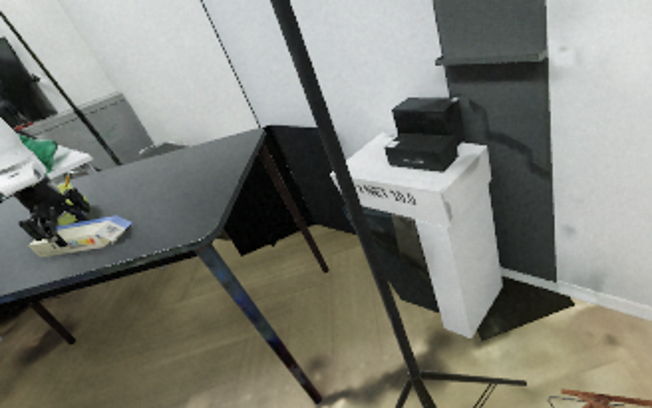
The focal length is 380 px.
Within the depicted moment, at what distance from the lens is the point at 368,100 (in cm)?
139.6

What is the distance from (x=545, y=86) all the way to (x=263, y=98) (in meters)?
1.338

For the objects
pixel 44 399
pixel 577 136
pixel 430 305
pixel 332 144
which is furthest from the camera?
pixel 44 399

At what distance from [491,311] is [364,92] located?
0.947 metres

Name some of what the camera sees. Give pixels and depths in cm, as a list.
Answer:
- black box (416, 114): 112.1 cm
- white carton (462, 186): 102.3 cm

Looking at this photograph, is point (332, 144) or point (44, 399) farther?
point (44, 399)

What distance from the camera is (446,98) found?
1.113 meters

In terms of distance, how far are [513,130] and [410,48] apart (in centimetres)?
41.3

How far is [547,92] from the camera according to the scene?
883mm

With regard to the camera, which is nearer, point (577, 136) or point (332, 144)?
point (332, 144)

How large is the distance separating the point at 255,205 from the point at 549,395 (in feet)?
5.200

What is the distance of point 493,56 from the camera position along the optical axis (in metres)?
0.898

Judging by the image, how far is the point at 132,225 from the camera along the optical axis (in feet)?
3.841

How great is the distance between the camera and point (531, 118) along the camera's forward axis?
960mm

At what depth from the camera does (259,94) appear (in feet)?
6.243

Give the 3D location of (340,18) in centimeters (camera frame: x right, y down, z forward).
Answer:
(8.9, -64.6, 126.2)

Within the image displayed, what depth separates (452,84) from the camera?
1.089m

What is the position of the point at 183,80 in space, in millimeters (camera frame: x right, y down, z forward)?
(-725, -747, 2383)
